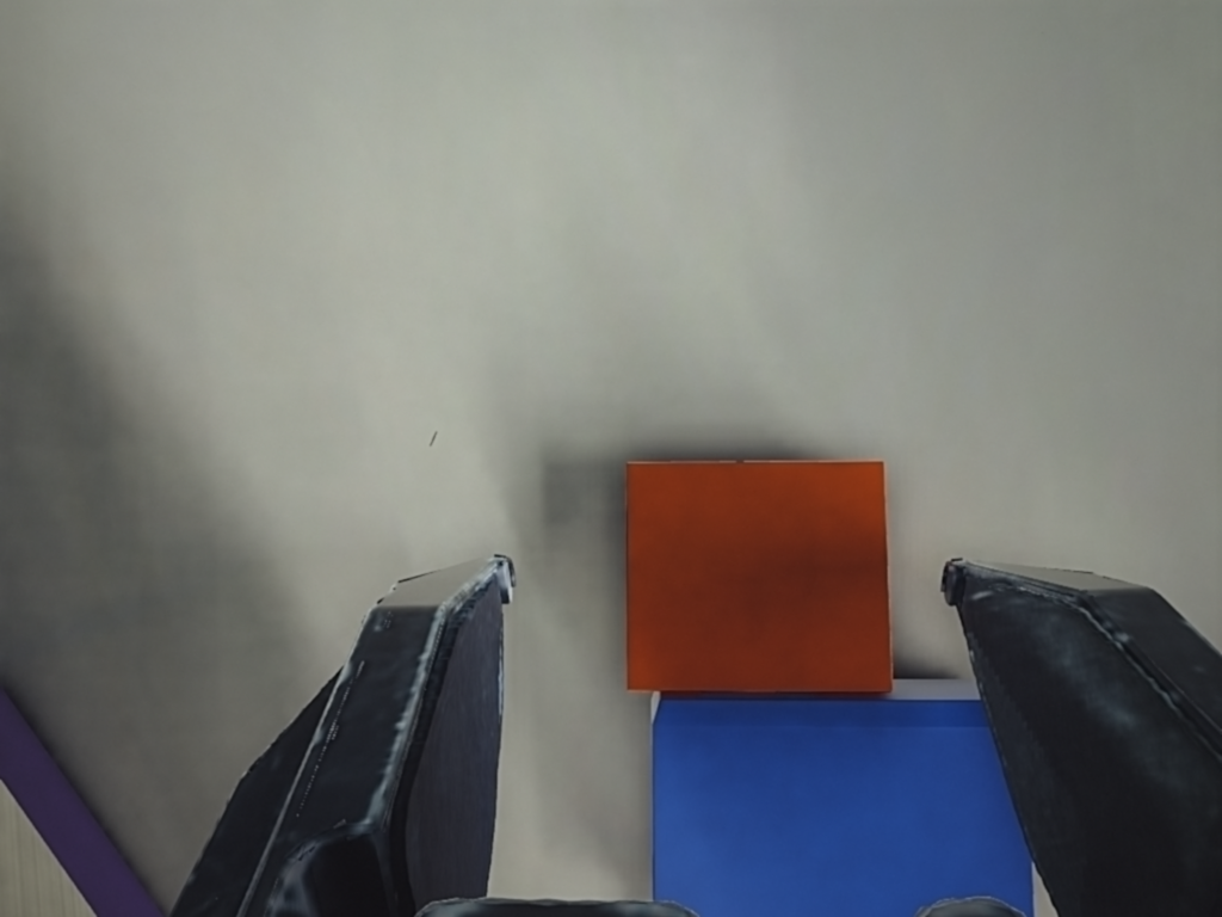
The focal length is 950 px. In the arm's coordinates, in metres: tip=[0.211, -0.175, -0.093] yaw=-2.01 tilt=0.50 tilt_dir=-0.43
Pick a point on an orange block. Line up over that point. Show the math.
Orange block: pixel (808, 576)
Where the gripper would land: (726, 573)
Gap right in the image ≈ 0.009 m
Gap up in the image ≈ -0.001 m
Image right, in the arm's axes = (cos(yaw), sin(yaw)) = (cos(-2.01), sin(-2.01)) = (-0.425, -0.905)
Image up, in the arm's axes = (-sin(yaw), cos(yaw)) = (0.905, -0.425)
Move = gap right × image right + gap up × image up = 0.009 × (-0.425, -0.905) + (-0.001) × (0.905, -0.425) = (-0.005, -0.008) m
Goal = tip + move = (0.211, -0.175) + (-0.005, -0.008) = (0.206, -0.183) m
Distance to move = √((-0.005)² + (-0.008)²) = 0.009 m
Lined up before moving (within 0.02 m)? 0.009 < 0.02, so yes
